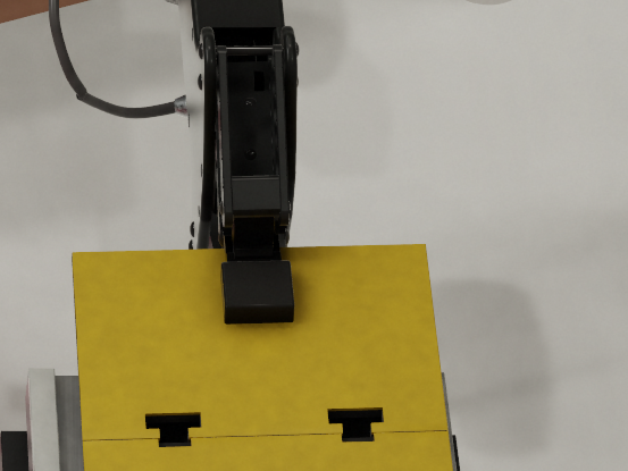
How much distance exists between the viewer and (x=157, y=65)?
155.7cm

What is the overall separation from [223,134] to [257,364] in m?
0.063

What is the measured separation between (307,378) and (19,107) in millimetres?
328

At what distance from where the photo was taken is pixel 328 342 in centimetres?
124.2

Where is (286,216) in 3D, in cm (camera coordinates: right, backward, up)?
(-0.7, -124.5, 0.5)

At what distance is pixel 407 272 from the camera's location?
1259 mm

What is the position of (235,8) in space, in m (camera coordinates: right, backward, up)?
(-0.022, -1.294, 0.063)

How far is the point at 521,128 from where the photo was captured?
1557 mm

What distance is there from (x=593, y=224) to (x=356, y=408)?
1.045 feet

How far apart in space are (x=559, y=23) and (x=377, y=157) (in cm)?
9.3

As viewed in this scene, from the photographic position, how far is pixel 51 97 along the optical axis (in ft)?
5.057

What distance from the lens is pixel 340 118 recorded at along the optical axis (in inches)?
61.03

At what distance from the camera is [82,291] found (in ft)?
4.099

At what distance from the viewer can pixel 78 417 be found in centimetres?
123.4

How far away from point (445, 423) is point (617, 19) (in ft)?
1.298

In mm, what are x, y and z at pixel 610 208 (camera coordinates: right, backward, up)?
(98, -1537, 9)

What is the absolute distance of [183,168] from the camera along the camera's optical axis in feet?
5.011
